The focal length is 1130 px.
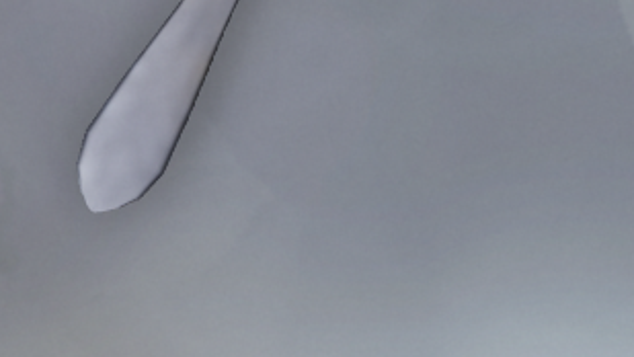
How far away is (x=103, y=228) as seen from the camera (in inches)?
10.67

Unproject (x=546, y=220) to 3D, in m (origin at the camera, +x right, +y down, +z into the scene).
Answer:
(0.055, 0.010, 0.267)

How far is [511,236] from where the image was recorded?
26.9 cm

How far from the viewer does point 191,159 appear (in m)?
0.267

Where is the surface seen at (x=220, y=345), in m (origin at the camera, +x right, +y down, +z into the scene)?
(-0.023, 0.040, 0.278)

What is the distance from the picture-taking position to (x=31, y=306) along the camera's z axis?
0.271 metres

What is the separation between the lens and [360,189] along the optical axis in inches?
10.54

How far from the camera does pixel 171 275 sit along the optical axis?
0.274 m

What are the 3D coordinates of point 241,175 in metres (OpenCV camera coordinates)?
(-0.018, -0.001, 0.268)

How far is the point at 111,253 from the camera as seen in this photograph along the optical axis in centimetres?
27.2

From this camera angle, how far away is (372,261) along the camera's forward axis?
27.3 cm

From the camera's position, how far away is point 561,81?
25.8cm
